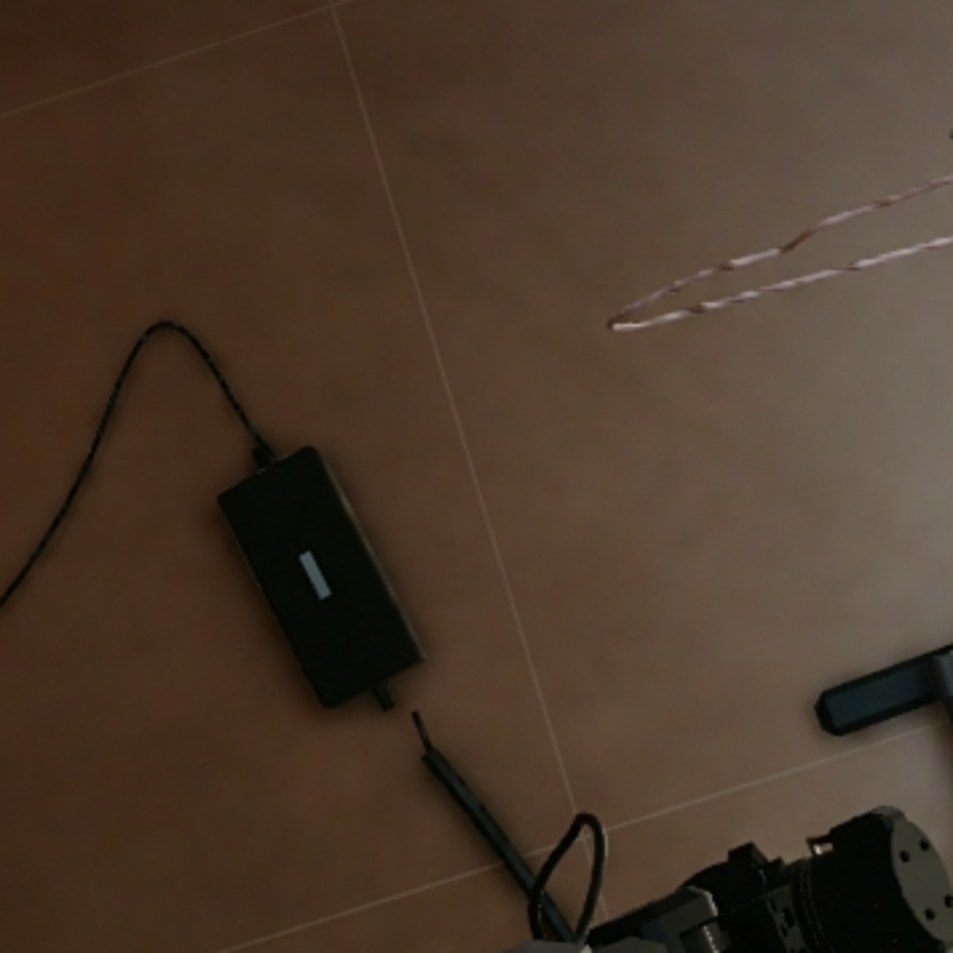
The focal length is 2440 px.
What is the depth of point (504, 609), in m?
2.112
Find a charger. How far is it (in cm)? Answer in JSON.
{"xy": [354, 646], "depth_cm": 208.6}
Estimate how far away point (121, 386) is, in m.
2.155
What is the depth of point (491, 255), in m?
2.143
